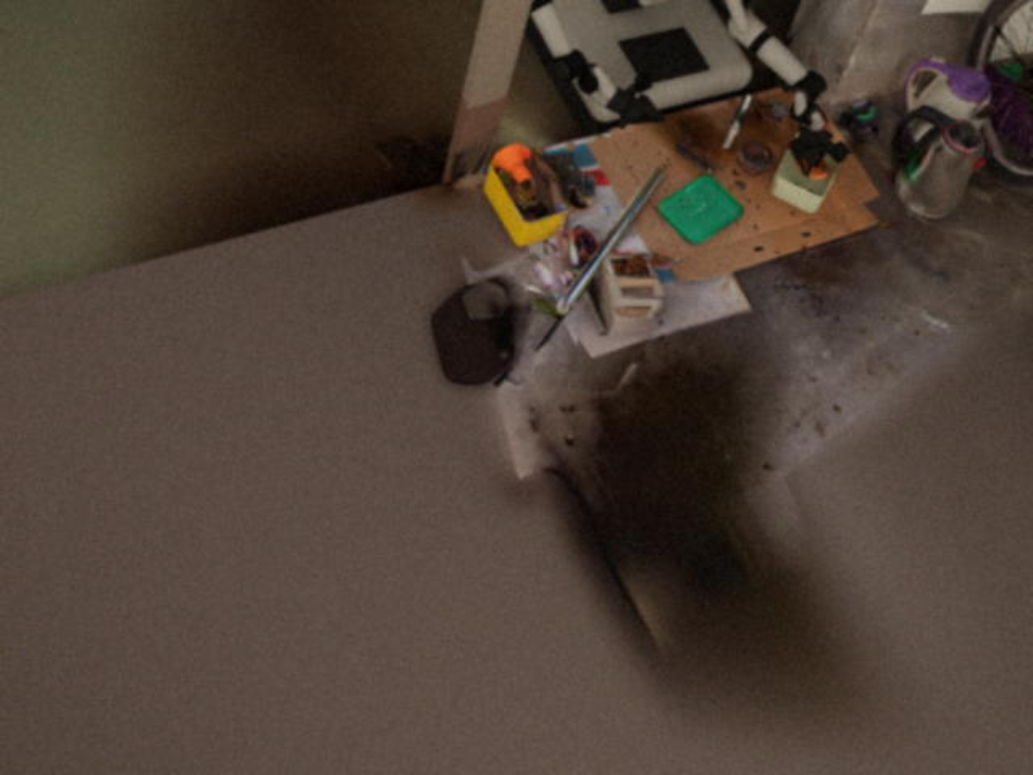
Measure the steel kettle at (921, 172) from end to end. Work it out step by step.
True size ≈ 24.9 cm
Opposite edges: (902, 203), (955, 119)
Apparent size = √((955 - 902)² + (203 - 119)²) = 99 px
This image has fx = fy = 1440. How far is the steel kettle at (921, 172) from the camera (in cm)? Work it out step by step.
Distance = focal length × true size / apparent size = 1440 × 24.9 / 99 = 362.2 cm
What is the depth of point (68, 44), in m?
3.599
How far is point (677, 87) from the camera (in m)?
3.669
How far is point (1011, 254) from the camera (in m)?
3.665
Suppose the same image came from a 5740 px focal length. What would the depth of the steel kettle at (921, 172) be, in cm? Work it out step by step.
Distance = focal length × true size / apparent size = 5740 × 24.9 / 99 = 1443.7 cm
